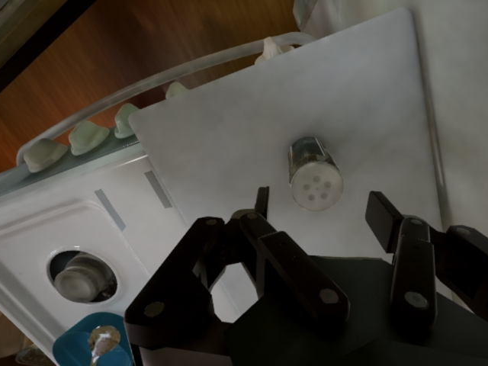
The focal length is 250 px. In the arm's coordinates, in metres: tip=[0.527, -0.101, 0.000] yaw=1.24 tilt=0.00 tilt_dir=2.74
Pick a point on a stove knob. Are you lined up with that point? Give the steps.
Stove knob: pixel (92, 137)
Spot straight below the gripper: (314, 189)
Offset right in the image ≈ -0.274 m
Offset up in the image ≈ -0.006 m, after correcting for the viewing angle (in raw pixels, the point is above the landing spot)
Image right, in the arm's axes = (cos(yaw), sin(yaw)) = (cos(1.24), sin(1.24)) = (0.325, 0.946)
Image up, in the arm's axes = (-sin(yaw), cos(yaw)) = (-0.946, 0.325)
Move = offset right × image right + offset up × image up = -0.274 × (0.325, 0.946) + (-0.006) × (-0.946, 0.325) = (-0.083, -0.261) m
Target = tip + move = (0.527, -0.101) + (-0.083, -0.261) = (0.444, -0.362) m
Distance to move = √((-0.083)² + (-0.261)²) = 0.274 m
Lined up (within 0.02 m)? 0.274 ≥ 0.02, so no
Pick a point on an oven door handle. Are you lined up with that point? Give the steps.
Oven door handle: pixel (213, 59)
Spot straight below the gripper: (314, 189)
Offset right in the image ≈ -0.131 m
Offset up in the image ≈ 0.098 m
Image right, in the arm's axes = (cos(yaw), sin(yaw)) = (cos(1.24), sin(1.24)) = (0.325, 0.946)
Image up, in the arm's axes = (-sin(yaw), cos(yaw)) = (-0.946, 0.325)
Move = offset right × image right + offset up × image up = -0.131 × (0.325, 0.946) + 0.098 × (-0.946, 0.325) = (-0.135, -0.092) m
Target = tip + move = (0.527, -0.101) + (-0.135, -0.092) = (0.392, -0.193) m
Distance to move = √((-0.135)² + (-0.092)²) = 0.163 m
Lined up (within 0.02 m)? 0.163 ≥ 0.02, so no
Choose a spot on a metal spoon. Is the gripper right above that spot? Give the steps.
Metal spoon: pixel (107, 340)
Spot straight below the gripper: (314, 189)
Offset right in the image ≈ -0.262 m
Offset up in the image ≈ -0.284 m
Image right, in the arm's axes = (cos(yaw), sin(yaw)) = (cos(1.24), sin(1.24)) = (0.325, 0.946)
Image up, in the arm's axes = (-sin(yaw), cos(yaw)) = (-0.946, 0.325)
Move = offset right × image right + offset up × image up = -0.262 × (0.325, 0.946) + (-0.284) × (-0.946, 0.325) = (0.184, -0.340) m
Target = tip + move = (0.527, -0.101) + (0.184, -0.340) = (0.711, -0.441) m
Distance to move = √(0.184² + (-0.340)²) = 0.387 m
Lined up (within 0.02 m)? 0.387 ≥ 0.02, so no
